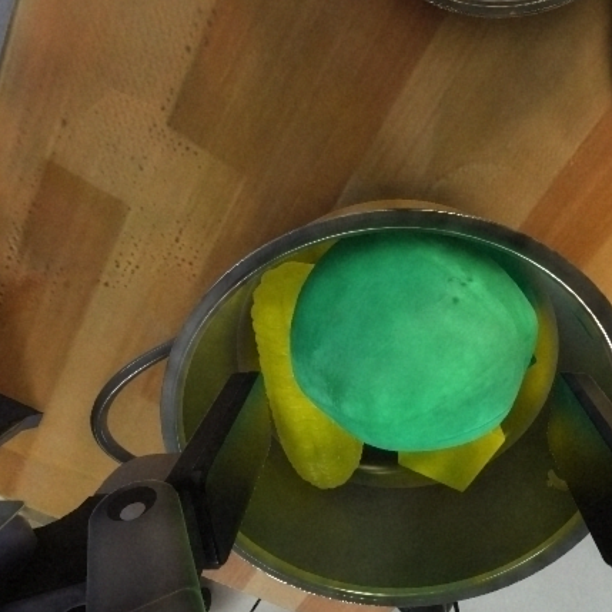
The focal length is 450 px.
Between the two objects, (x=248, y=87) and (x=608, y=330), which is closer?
(x=608, y=330)

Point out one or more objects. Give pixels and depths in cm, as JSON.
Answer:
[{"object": "green toy", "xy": [375, 348], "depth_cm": 9.7}]

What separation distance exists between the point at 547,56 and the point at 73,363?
213 millimetres

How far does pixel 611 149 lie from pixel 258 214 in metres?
0.12

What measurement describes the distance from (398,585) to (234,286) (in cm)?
11.8

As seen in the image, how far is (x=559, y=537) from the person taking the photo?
12.7 cm

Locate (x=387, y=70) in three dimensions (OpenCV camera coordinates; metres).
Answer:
(0.028, -0.076, 0.145)

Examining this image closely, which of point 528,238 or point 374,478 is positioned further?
point 374,478

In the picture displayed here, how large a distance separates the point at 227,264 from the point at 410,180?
0.07 m

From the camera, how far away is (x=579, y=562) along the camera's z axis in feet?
3.03

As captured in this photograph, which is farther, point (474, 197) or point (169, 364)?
point (474, 197)

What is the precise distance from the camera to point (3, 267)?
19.8 cm

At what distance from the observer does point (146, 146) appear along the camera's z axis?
0.557ft

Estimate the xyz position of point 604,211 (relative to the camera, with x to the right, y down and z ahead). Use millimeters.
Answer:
(108, -34, 146)

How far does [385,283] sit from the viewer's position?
98 mm

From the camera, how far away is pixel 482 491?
168 mm

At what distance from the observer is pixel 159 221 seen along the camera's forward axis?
17.9cm

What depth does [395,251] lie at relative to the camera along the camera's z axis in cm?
10.2
